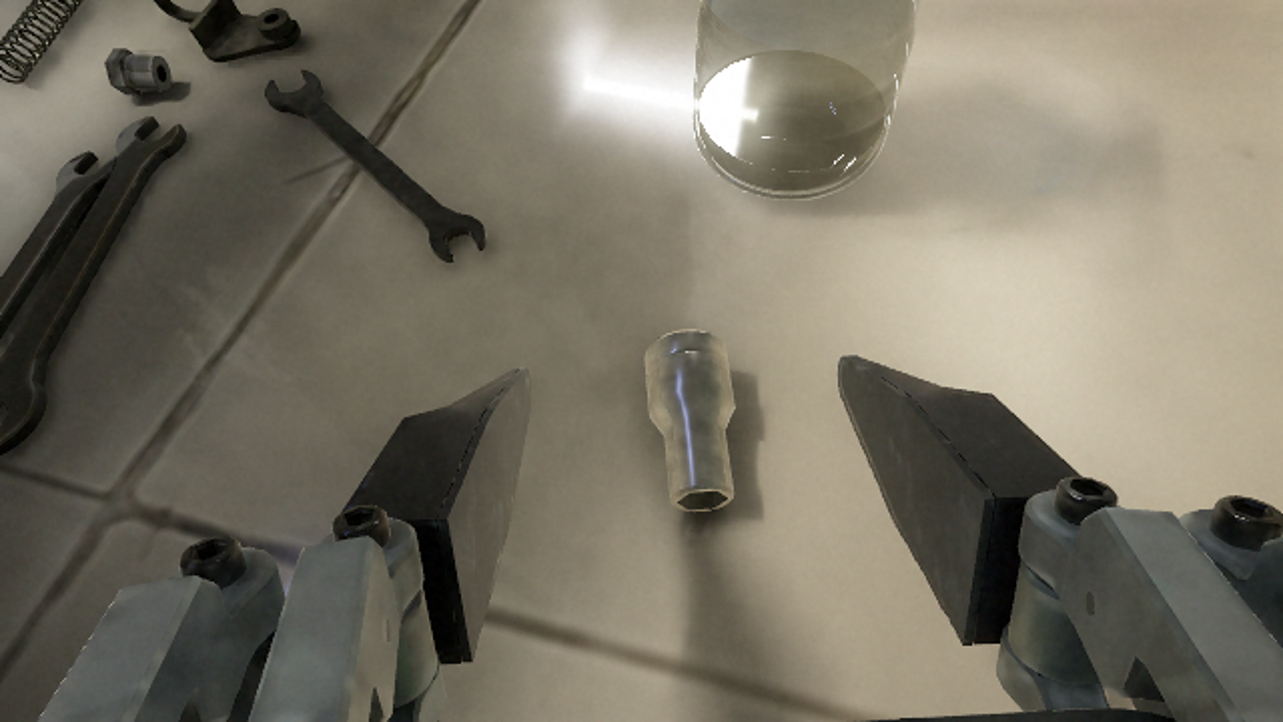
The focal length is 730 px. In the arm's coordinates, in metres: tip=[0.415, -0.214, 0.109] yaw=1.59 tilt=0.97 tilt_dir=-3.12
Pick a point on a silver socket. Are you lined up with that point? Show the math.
Silver socket: at (696, 462)
Spot straight below the gripper: (681, 450)
Gap right in the image ≈ 0.003 m
Gap up in the image ≈ -0.003 m
Image right, in the arm's axes = (cos(yaw), sin(yaw)) = (cos(1.59), sin(1.59)) = (-0.019, 1.000)
Image up, in the arm's axes = (-sin(yaw), cos(yaw)) = (-1.000, -0.019)
Move = gap right × image right + gap up × image up = 0.003 × (-0.019, 1.000) + (-0.003) × (-1.000, -0.019) = (0.003, 0.003) m
Goal = tip + move = (0.415, -0.214) + (0.003, 0.003) = (0.418, -0.211) m
Length of the move = √(0.003² + 0.003²) = 0.004 m
Lined up (within 0.02 m)? 0.004 < 0.02, so yes
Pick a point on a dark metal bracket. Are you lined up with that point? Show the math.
Dark metal bracket: at (249, 31)
Spot straight below the gripper: (681, 450)
Gap right in the image ≈ -0.157 m
Gap up in the image ≈ 0.194 m
Image right, in the arm's axes = (cos(yaw), sin(yaw)) = (cos(1.59), sin(1.59)) = (-0.019, 1.000)
Image up, in the arm's axes = (-sin(yaw), cos(yaw)) = (-1.000, -0.019)
Move = gap right × image right + gap up × image up = -0.157 × (-0.019, 1.000) + 0.194 × (-1.000, -0.019) = (-0.191, -0.161) m
Goal = tip + move = (0.415, -0.214) + (-0.191, -0.161) = (0.224, -0.375) m
Length of the move = √((-0.191)² + (-0.161)²) = 0.250 m
Lined up (within 0.02 m)? 0.250 ≥ 0.02, so no
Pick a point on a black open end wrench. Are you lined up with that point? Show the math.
Black open end wrench: at (37, 327)
Spot straight below the gripper: (681, 450)
Gap right in the image ≈ -0.181 m
Gap up in the image ≈ 0.052 m
Image right, in the arm's axes = (cos(yaw), sin(yaw)) = (cos(1.59), sin(1.59)) = (-0.019, 1.000)
Image up, in the arm's axes = (-sin(yaw), cos(yaw)) = (-1.000, -0.019)
Move = gap right × image right + gap up × image up = -0.181 × (-0.019, 1.000) + 0.052 × (-1.000, -0.019) = (-0.049, -0.182) m
Goal = tip + move = (0.415, -0.214) + (-0.049, -0.182) = (0.366, -0.396) m
Length of the move = √((-0.049)² + (-0.182)²) = 0.188 m
Lined up (within 0.02 m)? 0.188 ≥ 0.02, so no
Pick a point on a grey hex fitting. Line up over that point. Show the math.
Grey hex fitting: at (151, 71)
Spot straight below the gripper: (681, 450)
Gap right in the image ≈ -0.182 m
Gap up in the image ≈ 0.163 m
Image right, in the arm's axes = (cos(yaw), sin(yaw)) = (cos(1.59), sin(1.59)) = (-0.019, 1.000)
Image up, in the arm's axes = (-sin(yaw), cos(yaw)) = (-1.000, -0.019)
Move = gap right × image right + gap up × image up = -0.182 × (-0.019, 1.000) + 0.163 × (-1.000, -0.019) = (-0.160, -0.185) m
Goal = tip + move = (0.415, -0.214) + (-0.160, -0.185) = (0.255, -0.399) m
Length of the move = √((-0.160)² + (-0.185)²) = 0.245 m
Already lined up (within 0.02 m)? 0.245 ≥ 0.02, so no
